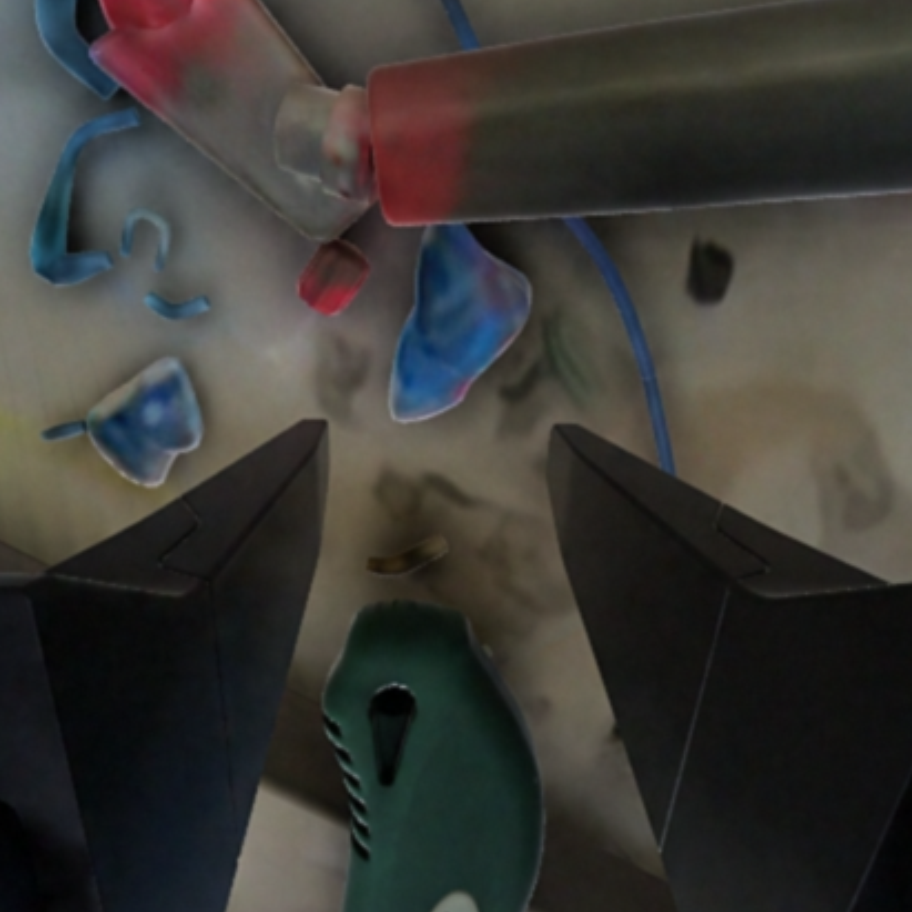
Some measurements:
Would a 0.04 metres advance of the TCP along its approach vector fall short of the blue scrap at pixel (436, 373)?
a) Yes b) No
b
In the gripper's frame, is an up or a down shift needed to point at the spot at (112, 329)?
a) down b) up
b
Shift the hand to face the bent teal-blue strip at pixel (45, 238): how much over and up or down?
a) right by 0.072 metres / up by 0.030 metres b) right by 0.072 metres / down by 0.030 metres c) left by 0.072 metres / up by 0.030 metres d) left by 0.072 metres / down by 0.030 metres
c
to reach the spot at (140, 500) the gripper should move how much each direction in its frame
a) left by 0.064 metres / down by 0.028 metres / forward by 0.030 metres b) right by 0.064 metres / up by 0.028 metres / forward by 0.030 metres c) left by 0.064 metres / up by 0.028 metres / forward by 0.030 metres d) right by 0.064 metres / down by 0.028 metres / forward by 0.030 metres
a
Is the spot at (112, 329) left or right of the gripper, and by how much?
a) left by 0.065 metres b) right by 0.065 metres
a
